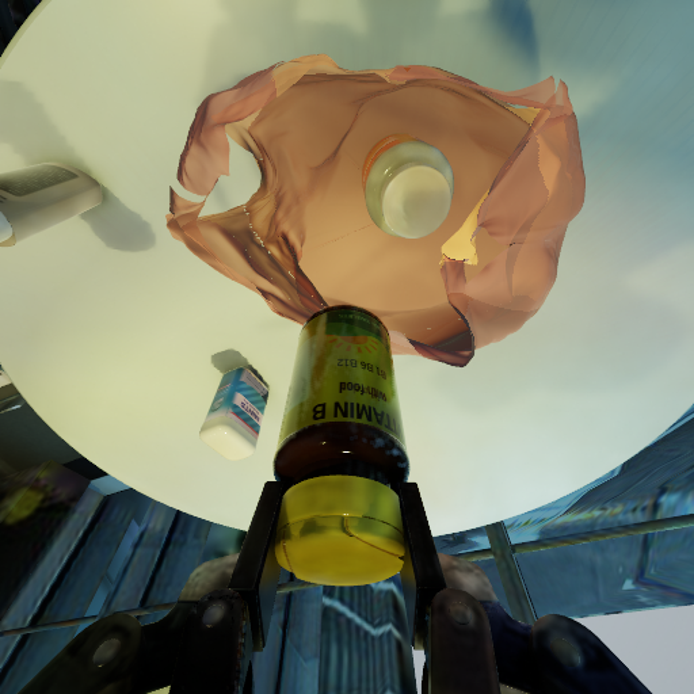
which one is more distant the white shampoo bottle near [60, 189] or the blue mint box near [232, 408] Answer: blue mint box
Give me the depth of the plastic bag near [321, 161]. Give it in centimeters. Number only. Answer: 24.1
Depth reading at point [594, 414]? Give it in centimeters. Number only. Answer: 45.7
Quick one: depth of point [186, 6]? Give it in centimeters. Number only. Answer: 20.4
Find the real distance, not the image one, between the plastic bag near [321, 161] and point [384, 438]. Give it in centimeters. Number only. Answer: 21.8
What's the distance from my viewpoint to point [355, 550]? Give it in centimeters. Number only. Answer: 8.8
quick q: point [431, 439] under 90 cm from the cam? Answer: Yep
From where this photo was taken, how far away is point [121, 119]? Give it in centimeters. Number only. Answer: 24.0
